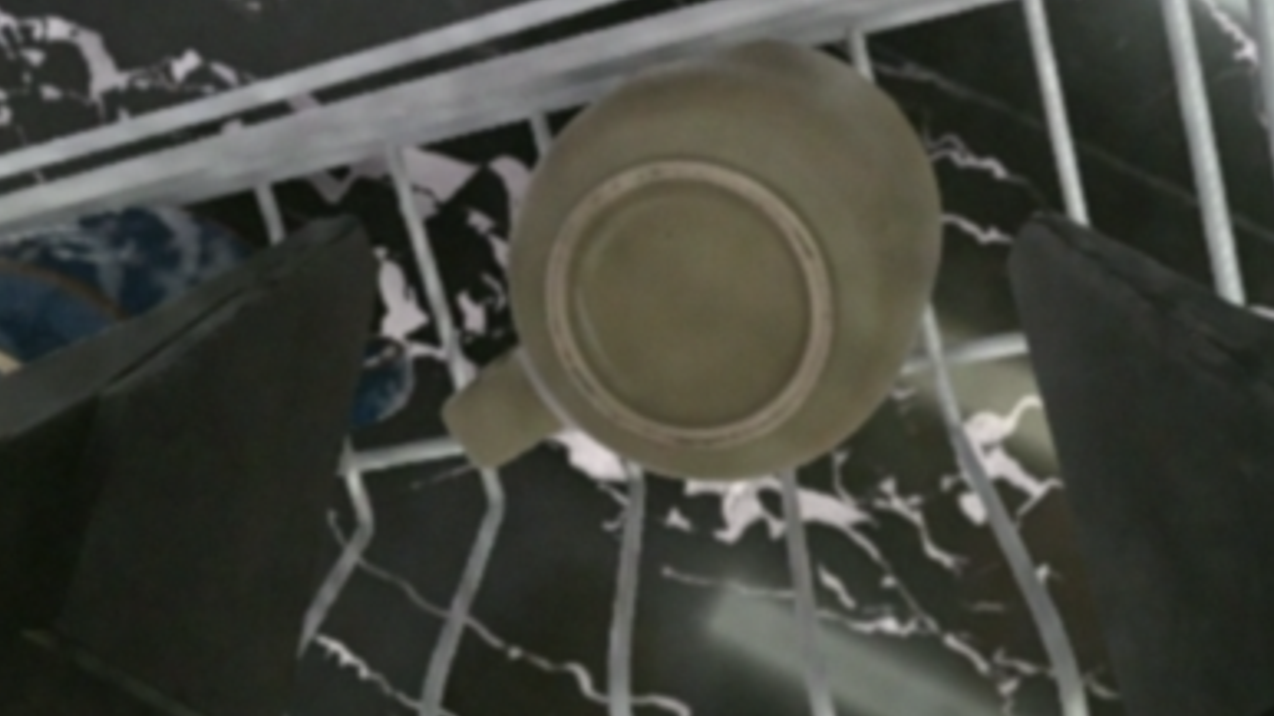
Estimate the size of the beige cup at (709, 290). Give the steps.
True size ≈ 7.0 cm
Endpoints: (645, 468), (800, 43)
Apparent size = √((800 − 645)² + (468 − 43)²) = 452 px
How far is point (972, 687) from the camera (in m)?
0.251
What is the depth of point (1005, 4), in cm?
21.6
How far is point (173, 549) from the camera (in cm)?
10.1
